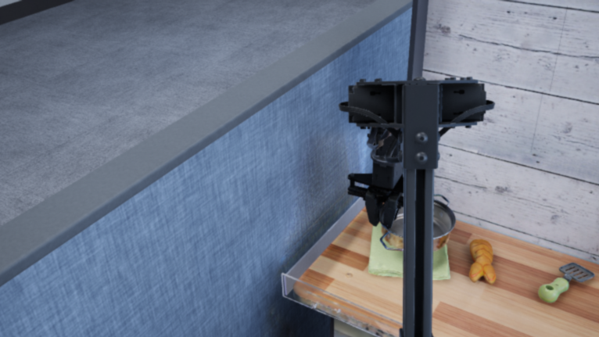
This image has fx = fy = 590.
Let me know whether the surface at (250, 151) is farther from the camera than 290 mm. Yes or no?
Yes

distance camera the surface at (404, 226)
~439 mm

Give me the difference in range between the surface at (113, 137) and the surface at (530, 80), the first being farther.
~1604 mm

